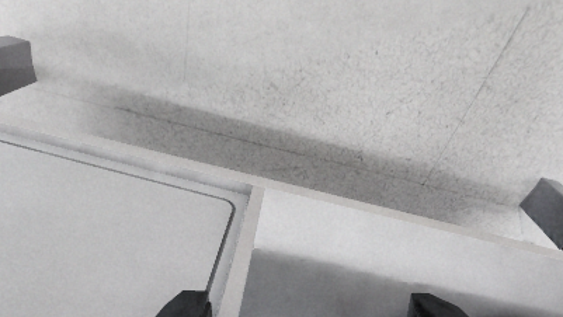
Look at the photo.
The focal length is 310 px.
Tell me which of the spot at pixel (40, 160) and the spot at pixel (289, 14) is more distant from the lens.
spot at pixel (289, 14)
Tell me which of the spot at pixel (91, 104) and the spot at pixel (91, 316) is more distant from the lens.
spot at pixel (91, 104)
Tell me which of the spot at pixel (188, 128) and the spot at pixel (288, 39) is more distant from the lens.
spot at pixel (188, 128)
How much distance separates the camera from the spot at pixel (91, 6)? Measure in cm.
31
Taking depth into account, what's the distance between the spot at pixel (40, 160) and the spot at pixel (91, 104)? Measure in cm.
19
